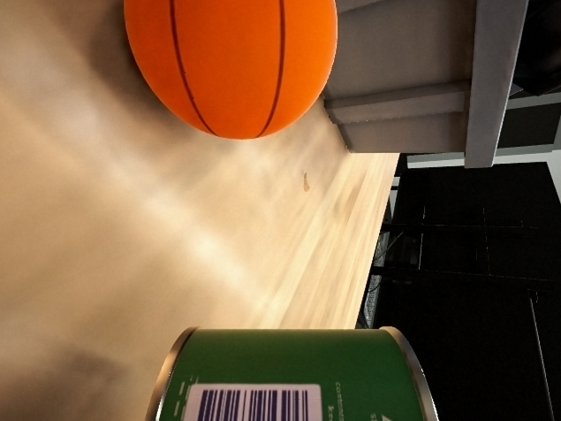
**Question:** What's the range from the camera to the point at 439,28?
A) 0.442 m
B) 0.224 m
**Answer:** B) 0.224 m

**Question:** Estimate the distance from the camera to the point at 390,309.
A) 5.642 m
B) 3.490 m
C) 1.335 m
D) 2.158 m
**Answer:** C) 1.335 m

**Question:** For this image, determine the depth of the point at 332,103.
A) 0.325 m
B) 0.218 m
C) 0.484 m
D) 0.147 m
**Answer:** A) 0.325 m

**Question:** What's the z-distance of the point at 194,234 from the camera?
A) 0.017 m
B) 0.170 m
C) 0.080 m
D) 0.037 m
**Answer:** B) 0.170 m

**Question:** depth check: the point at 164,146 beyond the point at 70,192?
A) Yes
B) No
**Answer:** A) Yes

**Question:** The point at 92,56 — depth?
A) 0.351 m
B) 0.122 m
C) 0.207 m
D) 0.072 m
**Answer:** B) 0.122 m

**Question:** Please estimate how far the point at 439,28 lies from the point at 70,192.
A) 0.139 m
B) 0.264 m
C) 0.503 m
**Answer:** B) 0.264 m

